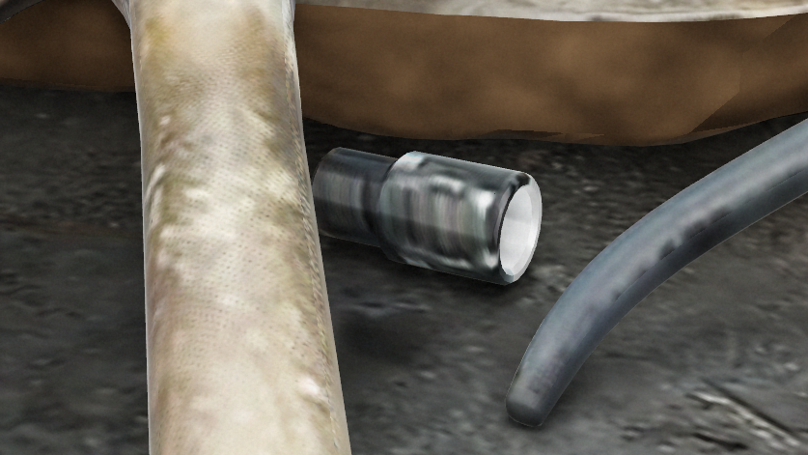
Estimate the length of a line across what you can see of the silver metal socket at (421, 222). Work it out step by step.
Actual size ≈ 2.1 cm
Edge pixels: (412, 265), (436, 155)
Size in pixels = √((436 - 412)² + (265 - 155)²) = 113 px
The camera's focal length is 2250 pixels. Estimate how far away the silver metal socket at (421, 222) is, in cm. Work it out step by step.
Distance from the camera = focal length · actual size / size in pixels = 2250 · 2.1 / 113 = 41.8 cm
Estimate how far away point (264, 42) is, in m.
0.370
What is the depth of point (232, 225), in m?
0.334
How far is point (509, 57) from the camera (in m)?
0.417
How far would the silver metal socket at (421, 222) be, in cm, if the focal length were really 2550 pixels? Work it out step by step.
Distance from the camera = focal length · actual size / size in pixels = 2550 · 2.1 / 113 = 47.4 cm
